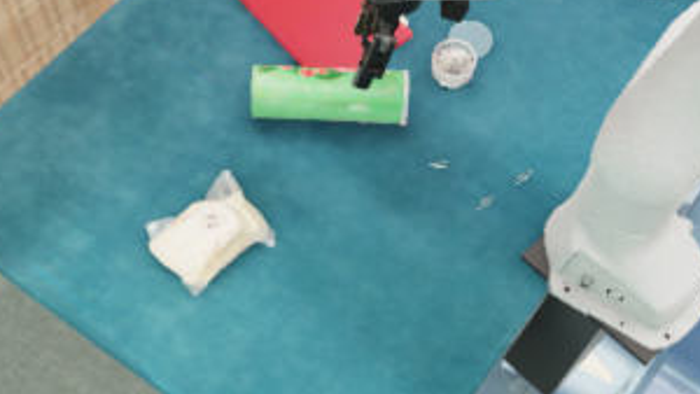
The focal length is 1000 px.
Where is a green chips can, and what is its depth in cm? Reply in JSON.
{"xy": [320, 94], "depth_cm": 127.2}
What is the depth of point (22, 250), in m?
1.215
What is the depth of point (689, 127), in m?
0.884
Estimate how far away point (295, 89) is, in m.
1.270
